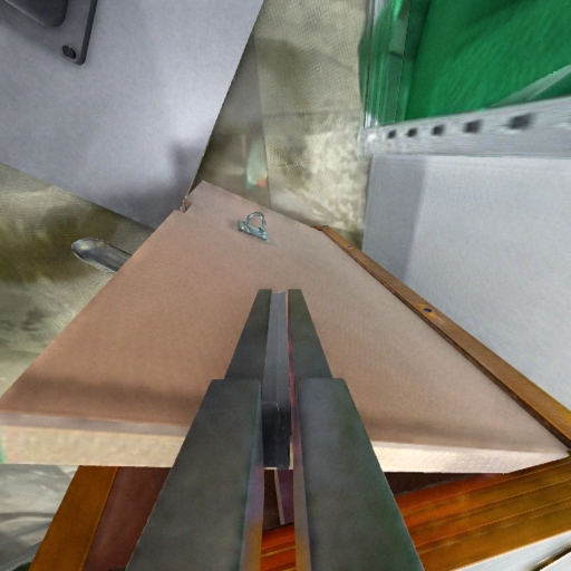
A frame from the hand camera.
Looking through the wrist camera, do I go up or down to face the metal shelf rack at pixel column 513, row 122 head-on?

up

Nearest to the fingers out of the spot at pixel column 148, row 69 and the spot at pixel column 282, row 483?

spot at pixel column 282, row 483

Please tell me if, in the camera image, the end effector must shift up or down to be aimed at the spot at pixel column 30, row 28.

up

Should the hand be moved left or right to match up with the metal shelf rack?

right

What lateral correction lines the TCP up with the spot at pixel column 30, row 28, in centimetres? A rough figure will do. Leave out the unit. Use signs: + is right.

-25

